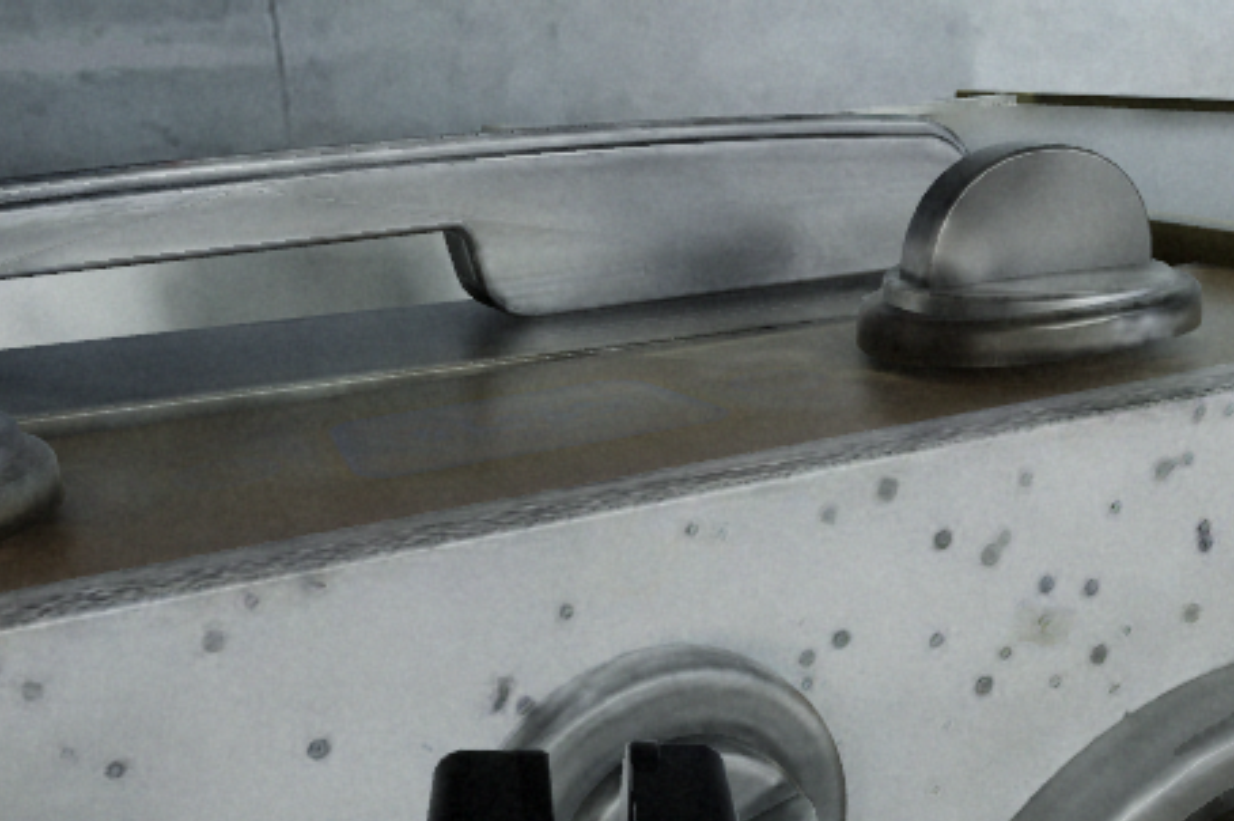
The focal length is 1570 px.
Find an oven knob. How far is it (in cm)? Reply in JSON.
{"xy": [1064, 216], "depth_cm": 26.1}
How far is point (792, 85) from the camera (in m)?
0.807
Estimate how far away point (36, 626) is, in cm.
17.0
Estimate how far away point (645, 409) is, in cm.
25.1
